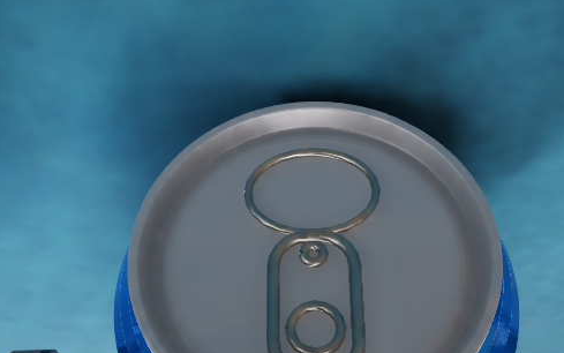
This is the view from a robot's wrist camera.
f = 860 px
Query: From where this photo was taken, how far away is the surface at (65, 200), in cm?
Result: Roughly 17.6 centimeters.
Query: Along the viewing direction, how far away is the surface at (22, 132), in cm?
Result: 15.6 centimeters or so.
Query: The surface at (22, 132) is how far from the surface at (461, 75), in cm?
Result: Around 7.9 centimeters, point to point.
Query: Estimate depth: the surface at (64, 46). Measure in cm.
Result: It's 13.7 centimeters away.
Query: what is distance of the surface at (132, 100) to the camera
Measure in cm.
Result: Estimated at 14.9 centimeters.
Query: Camera distance of the surface at (114, 35), in cm?
Result: The depth is 13.5 centimeters.
